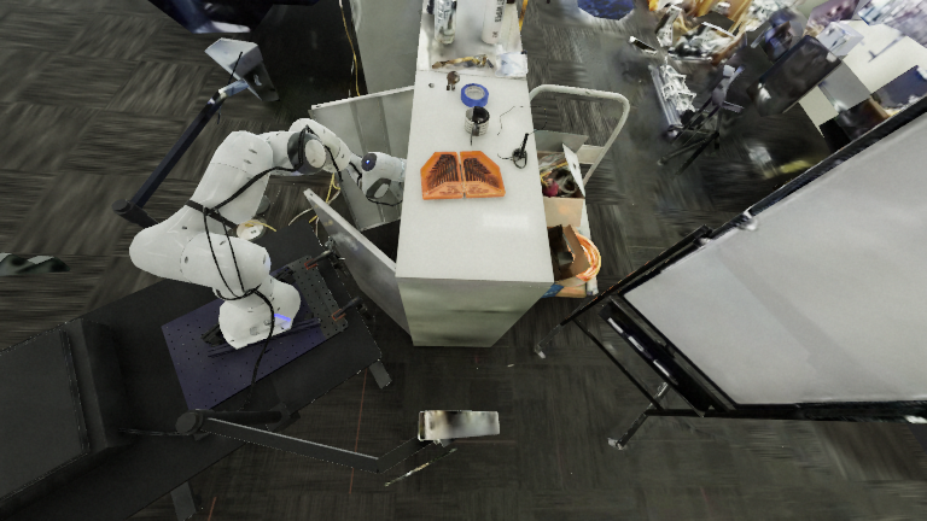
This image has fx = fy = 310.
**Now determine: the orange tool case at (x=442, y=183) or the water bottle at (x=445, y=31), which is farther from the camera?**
the water bottle

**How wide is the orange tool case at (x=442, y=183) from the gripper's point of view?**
271 mm

